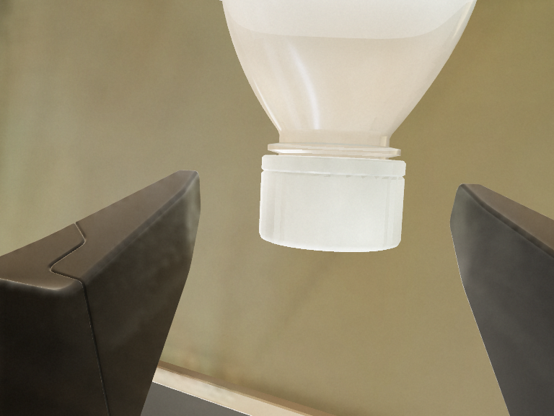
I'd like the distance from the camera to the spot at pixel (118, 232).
It's about 0.074 m away.

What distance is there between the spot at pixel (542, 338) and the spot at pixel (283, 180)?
My estimate is 0.055 m.

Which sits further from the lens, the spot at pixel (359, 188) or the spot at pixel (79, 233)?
The spot at pixel (359, 188), it's more distant.

